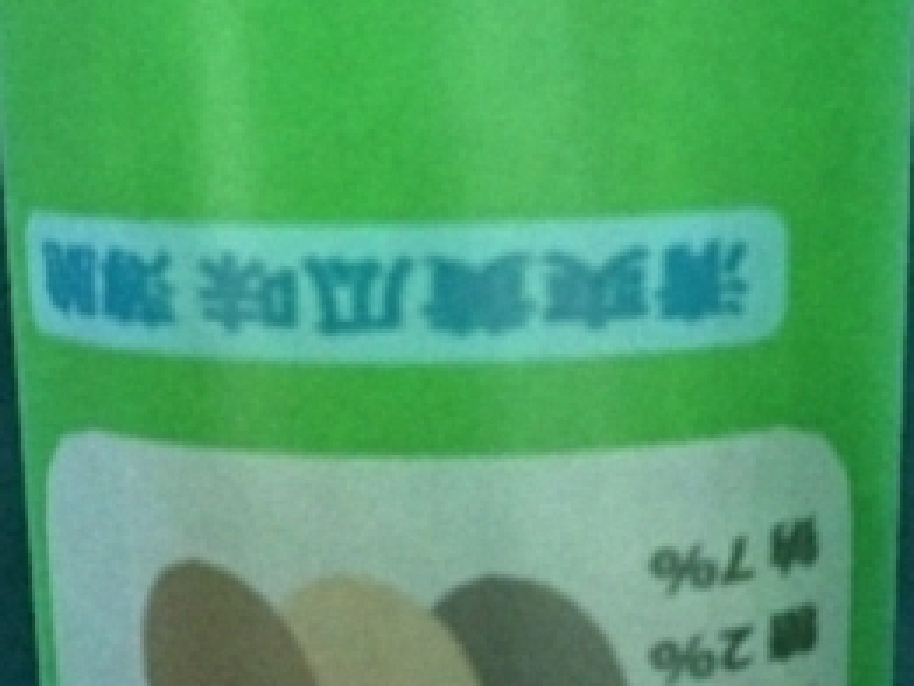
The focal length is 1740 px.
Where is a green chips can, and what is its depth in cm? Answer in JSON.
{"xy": [481, 537], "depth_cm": 10.1}
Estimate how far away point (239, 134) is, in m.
0.098
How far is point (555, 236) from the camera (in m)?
0.097
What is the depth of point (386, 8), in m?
0.094
